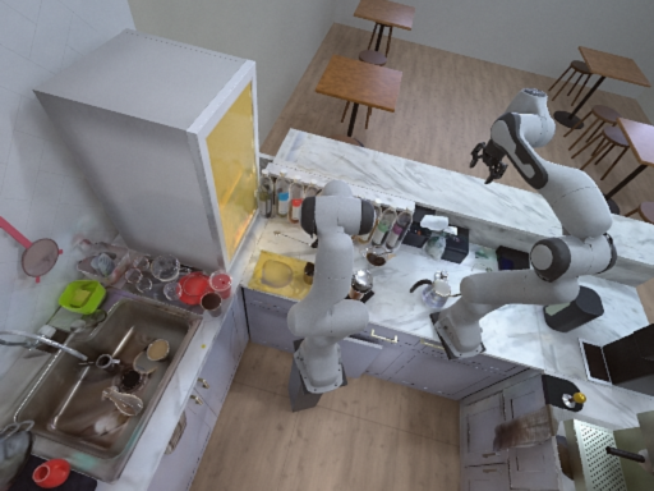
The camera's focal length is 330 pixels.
Range to the spot at pixel column 517, row 244 (feet)? Return JSON.

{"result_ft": 5.6}

camera to the steel gooseneck kettle near column 441, row 292 distance pls
Measure in feet. Return JSON.

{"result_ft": 4.8}

For the spot at pixel column 318, row 302 and the green label bottle near column 383, row 221, which is farther from the camera? Return JSON.

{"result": "green label bottle near column 383, row 221"}

Please compare the spot at pixel column 350, row 404 and the large grey cabinet near column 151, row 105 and say which is nearer to the camera. Return JSON.

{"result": "large grey cabinet near column 151, row 105"}

So how far away from us is the spot at pixel column 40, row 264 in this picture (feet)? Return JSON.

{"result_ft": 3.7}

Give me the range from the camera to the spot at pixel column 425, row 420. Measure in feet. Return JSON.

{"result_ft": 6.6}

